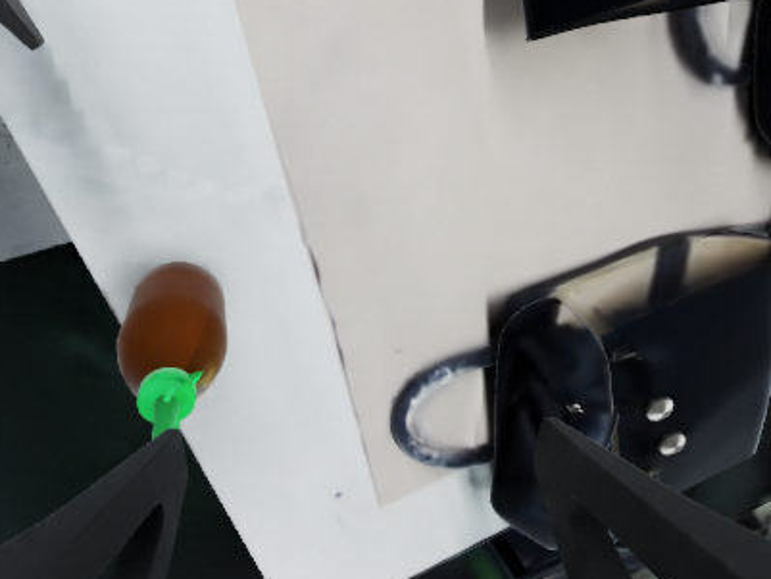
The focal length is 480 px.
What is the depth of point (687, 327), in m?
0.387
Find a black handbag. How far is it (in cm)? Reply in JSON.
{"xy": [687, 329], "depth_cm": 38.8}
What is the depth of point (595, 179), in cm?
38.2
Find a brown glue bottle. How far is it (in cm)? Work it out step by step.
Position in the image: (181, 314)
Edges: (119, 329), (226, 329)
Size in pixels = 226 - 119 = 107 px
True size ≈ 5.7 cm
Distance from the camera = focal length · true size / size in pixels = 480 · 5.7 / 107 = 25.6 cm
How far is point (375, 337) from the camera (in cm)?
38.3
